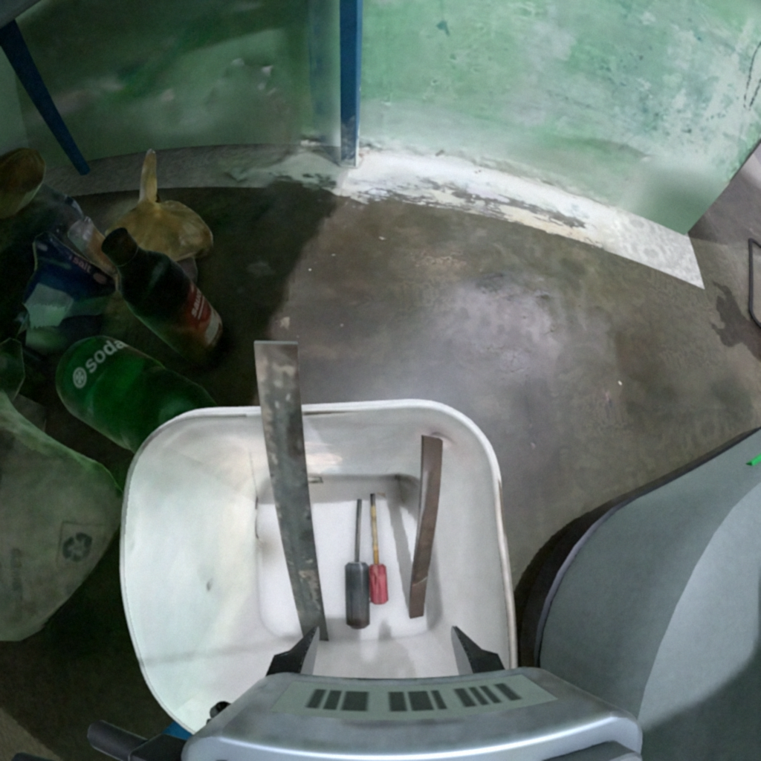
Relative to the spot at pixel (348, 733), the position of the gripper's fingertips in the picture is higher.
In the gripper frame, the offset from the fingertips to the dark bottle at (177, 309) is 21.5 centimeters to the left, 19.7 centimeters up and 19.8 centimeters forward.
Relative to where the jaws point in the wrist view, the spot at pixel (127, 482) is 5.3 centimeters up.
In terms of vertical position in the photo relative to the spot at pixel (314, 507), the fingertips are further down.
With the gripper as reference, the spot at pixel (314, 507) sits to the left.
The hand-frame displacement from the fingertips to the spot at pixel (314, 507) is 7.8 centimeters to the left, 2.0 centimeters down and 26.8 centimeters forward.
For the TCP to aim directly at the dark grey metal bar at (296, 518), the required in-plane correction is 6.1 centimeters to the left and 2.2 centimeters up.
